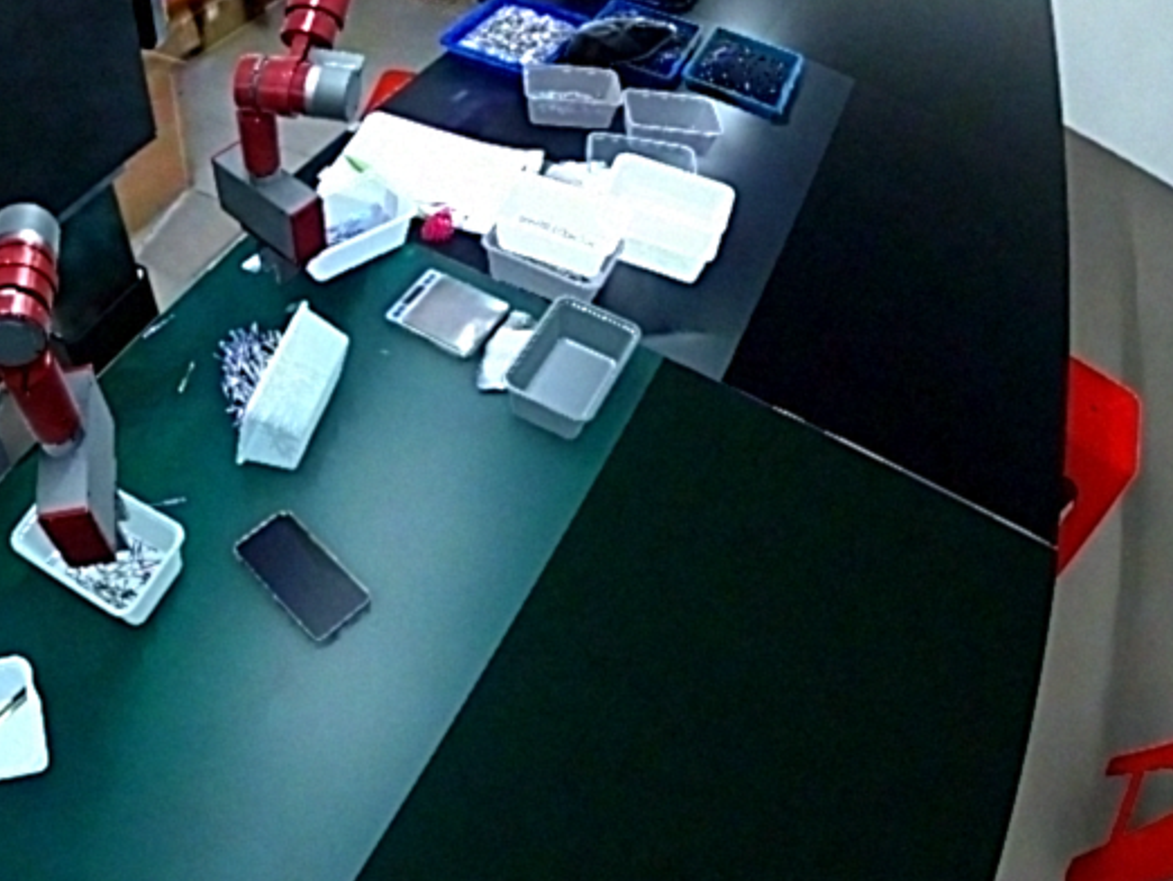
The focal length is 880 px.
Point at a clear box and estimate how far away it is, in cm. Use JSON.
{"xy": [578, 356], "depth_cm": 110.9}
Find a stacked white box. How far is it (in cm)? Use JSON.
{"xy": [574, 205], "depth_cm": 115.8}
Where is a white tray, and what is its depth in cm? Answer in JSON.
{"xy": [353, 196], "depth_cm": 120.5}
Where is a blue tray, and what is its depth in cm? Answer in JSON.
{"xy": [697, 86], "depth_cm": 153.6}
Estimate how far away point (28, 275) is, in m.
0.544
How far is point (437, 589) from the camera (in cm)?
90.1
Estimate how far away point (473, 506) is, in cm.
96.6
